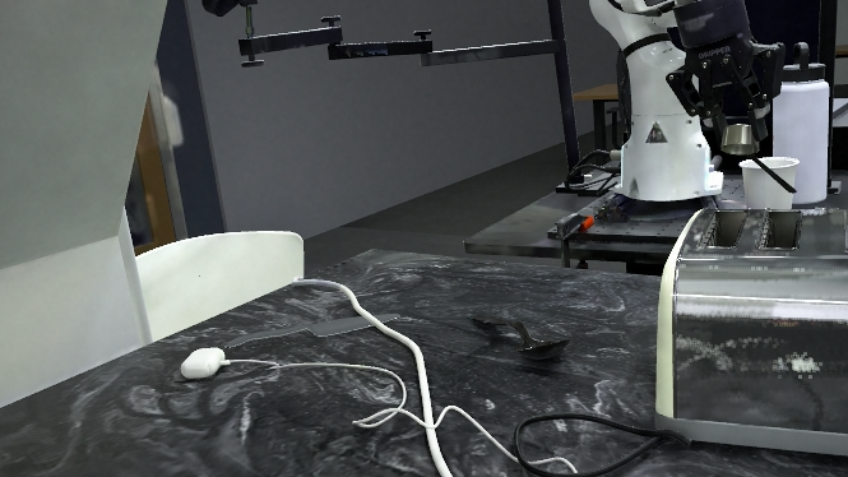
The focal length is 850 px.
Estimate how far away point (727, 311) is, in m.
0.726
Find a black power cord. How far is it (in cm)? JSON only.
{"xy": [638, 452], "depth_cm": 75.0}
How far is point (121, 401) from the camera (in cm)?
100.1
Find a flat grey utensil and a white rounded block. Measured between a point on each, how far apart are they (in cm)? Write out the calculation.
Flat grey utensil: at (355, 325), depth ≈ 116.3 cm
White rounded block: at (208, 359), depth ≈ 104.6 cm
Offset across the image ≈ 17.1 cm
Depth offset = 116.3 − 104.6 = 11.7 cm
Total distance = √(offset across the image² + depth offset²) = √(17.1² + 11.7²) = 20.7 cm
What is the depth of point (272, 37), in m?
1.396
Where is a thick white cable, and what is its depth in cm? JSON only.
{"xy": [356, 305], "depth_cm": 120.9}
